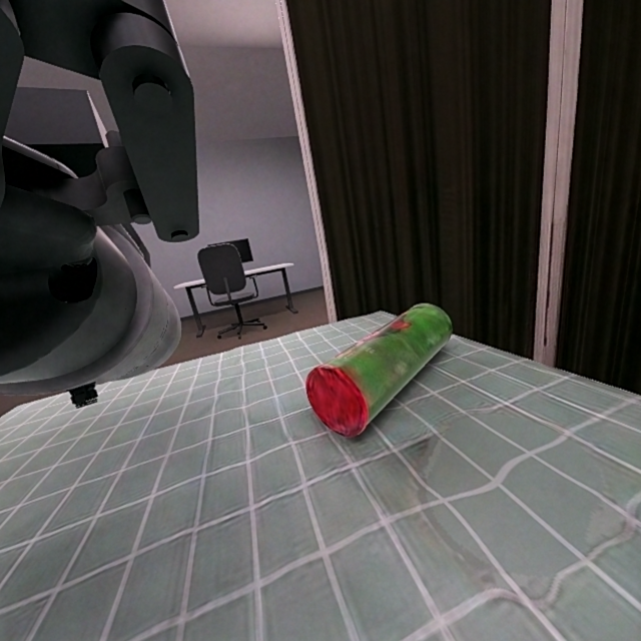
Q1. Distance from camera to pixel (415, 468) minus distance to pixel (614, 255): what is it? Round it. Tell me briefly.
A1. -24 cm.

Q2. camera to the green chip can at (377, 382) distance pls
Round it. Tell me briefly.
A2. About 23 cm.

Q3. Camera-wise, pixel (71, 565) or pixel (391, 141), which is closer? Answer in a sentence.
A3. Pixel (71, 565) is nearer the lens.

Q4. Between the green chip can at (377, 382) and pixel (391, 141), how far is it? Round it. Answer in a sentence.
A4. I get 54 cm.

